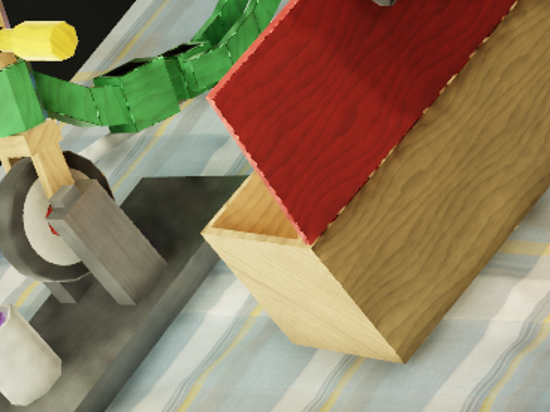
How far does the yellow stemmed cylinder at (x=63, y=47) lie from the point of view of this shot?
144 centimeters
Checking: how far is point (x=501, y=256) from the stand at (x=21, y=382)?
23 centimeters
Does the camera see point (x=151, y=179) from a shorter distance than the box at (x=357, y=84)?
nope
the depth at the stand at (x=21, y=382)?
147 centimeters
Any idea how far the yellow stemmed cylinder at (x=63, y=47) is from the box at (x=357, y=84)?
17 centimeters
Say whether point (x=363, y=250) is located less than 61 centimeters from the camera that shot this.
nope
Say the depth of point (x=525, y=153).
137 centimeters
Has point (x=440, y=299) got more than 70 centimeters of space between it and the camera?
yep
